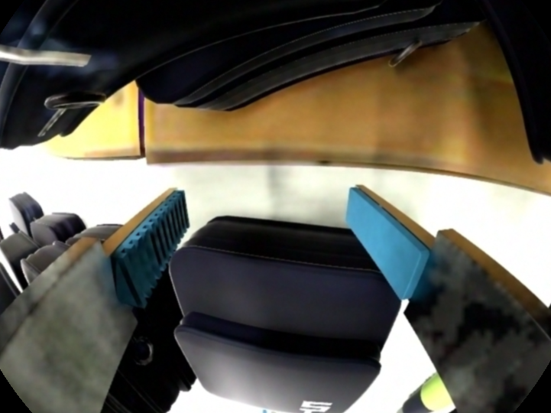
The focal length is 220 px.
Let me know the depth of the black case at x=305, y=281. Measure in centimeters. 10.0 cm.
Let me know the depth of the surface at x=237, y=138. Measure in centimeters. 13.3 cm.
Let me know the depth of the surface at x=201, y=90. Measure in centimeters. 7.0 cm.
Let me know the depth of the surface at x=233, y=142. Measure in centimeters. 13.4 cm.
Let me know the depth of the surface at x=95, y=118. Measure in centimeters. 14.7 cm.
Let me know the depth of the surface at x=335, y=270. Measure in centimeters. 9.7 cm.
